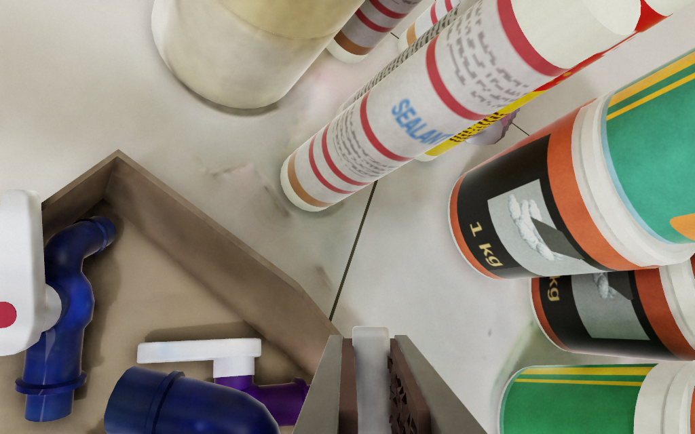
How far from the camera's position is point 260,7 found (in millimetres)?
214

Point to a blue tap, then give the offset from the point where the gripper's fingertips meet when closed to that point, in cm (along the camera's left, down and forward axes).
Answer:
(53, 320), offset (12.6, 0.0, 6.4)

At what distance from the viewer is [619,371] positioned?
0.29 meters

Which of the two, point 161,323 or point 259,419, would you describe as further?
point 161,323

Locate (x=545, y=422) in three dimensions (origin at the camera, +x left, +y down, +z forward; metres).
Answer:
(-0.133, 0.139, 0.307)

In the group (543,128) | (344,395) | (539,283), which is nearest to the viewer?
(344,395)

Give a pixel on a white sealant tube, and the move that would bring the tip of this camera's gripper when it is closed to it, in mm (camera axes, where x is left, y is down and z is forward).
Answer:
(430, 80), offset (-27, -97, 58)

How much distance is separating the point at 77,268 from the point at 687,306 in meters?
0.34

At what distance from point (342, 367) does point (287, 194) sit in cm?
21.7

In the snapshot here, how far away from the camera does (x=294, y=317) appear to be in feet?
0.79

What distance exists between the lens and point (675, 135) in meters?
0.22

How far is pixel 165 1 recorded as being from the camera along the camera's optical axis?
25.2cm

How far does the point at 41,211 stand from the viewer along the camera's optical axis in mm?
180

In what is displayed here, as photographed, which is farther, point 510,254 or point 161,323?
point 510,254

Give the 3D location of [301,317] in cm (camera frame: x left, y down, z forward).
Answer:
(2.4, 5.3, 23.9)

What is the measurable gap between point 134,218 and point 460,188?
0.786 feet

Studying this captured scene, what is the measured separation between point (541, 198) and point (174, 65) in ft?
0.80

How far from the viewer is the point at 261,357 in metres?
0.27

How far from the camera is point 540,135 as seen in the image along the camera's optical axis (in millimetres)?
306
